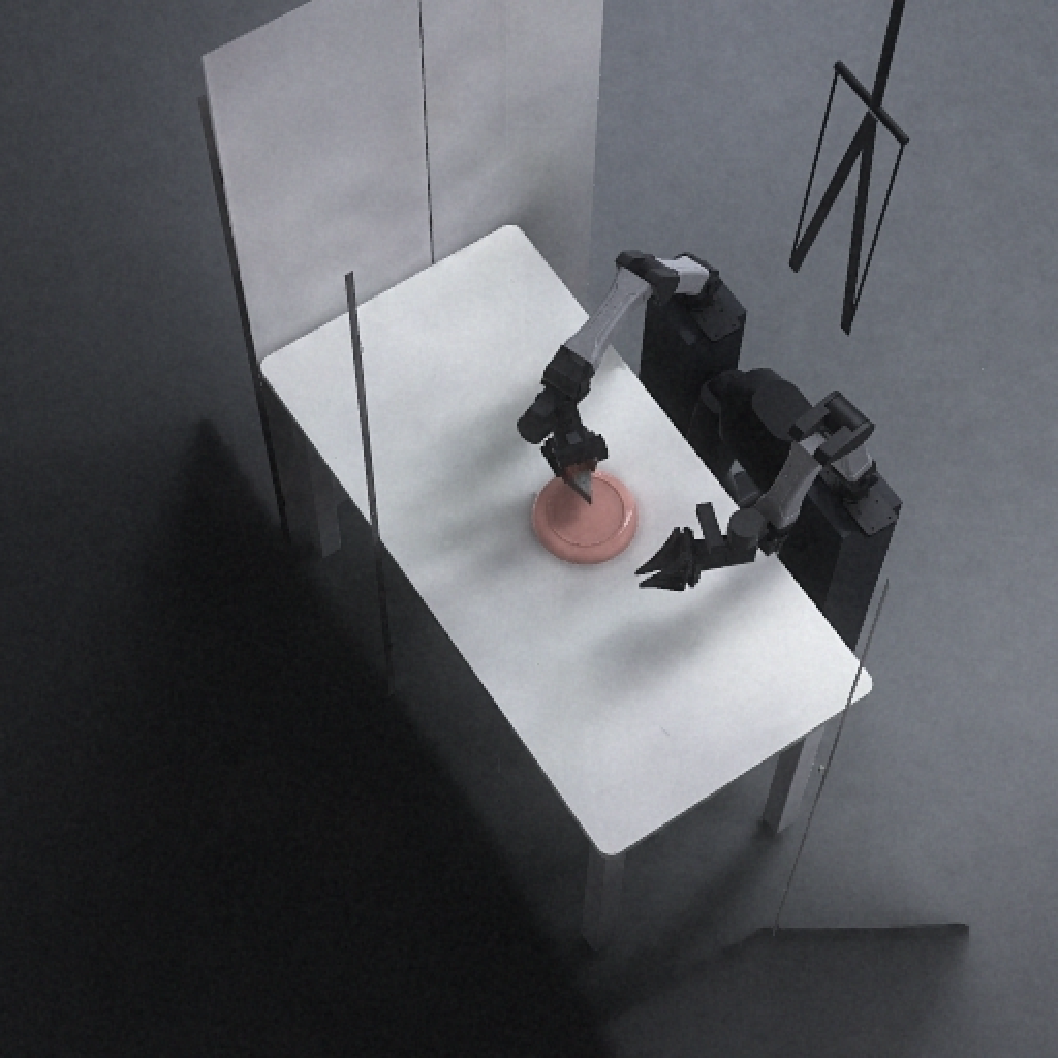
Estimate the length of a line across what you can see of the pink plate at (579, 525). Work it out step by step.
True span ≈ 19.6 cm
Edge pixels: (535, 529), (638, 508)
Span in the image = √((638 - 535)² + (529 - 508)²) = 105 px
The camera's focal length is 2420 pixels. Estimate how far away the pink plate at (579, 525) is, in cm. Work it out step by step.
Distance = focal length · true span / span in the image = 2420 · 19.6 / 105 = 451.7 cm
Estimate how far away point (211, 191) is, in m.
5.745
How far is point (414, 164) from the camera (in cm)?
444.1
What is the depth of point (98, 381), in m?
5.512
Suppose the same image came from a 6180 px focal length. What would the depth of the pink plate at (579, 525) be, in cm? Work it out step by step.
Distance = focal length · true span / span in the image = 6180 · 19.6 / 105 = 1153.6 cm
